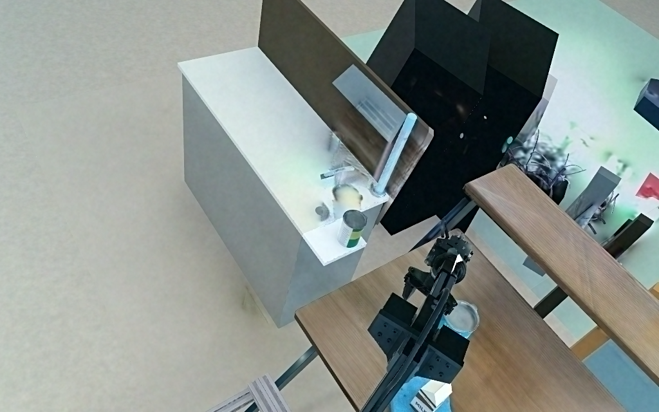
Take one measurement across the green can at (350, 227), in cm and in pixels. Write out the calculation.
Physical size: about 9.9 cm
Edge pixels: (343, 245), (358, 210)
Size in the image = sqrt((358 - 343)^2 + (245 - 210)^2) = 38 px
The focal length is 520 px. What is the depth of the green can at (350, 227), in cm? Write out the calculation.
Distance from the camera = focal length * physical size / size in the image = 520 * 9.9 / 38 = 135.5 cm
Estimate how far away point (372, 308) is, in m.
1.017
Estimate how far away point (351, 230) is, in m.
1.260
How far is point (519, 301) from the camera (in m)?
1.097
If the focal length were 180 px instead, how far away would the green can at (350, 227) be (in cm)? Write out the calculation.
Distance from the camera = focal length * physical size / size in the image = 180 * 9.9 / 38 = 46.9 cm
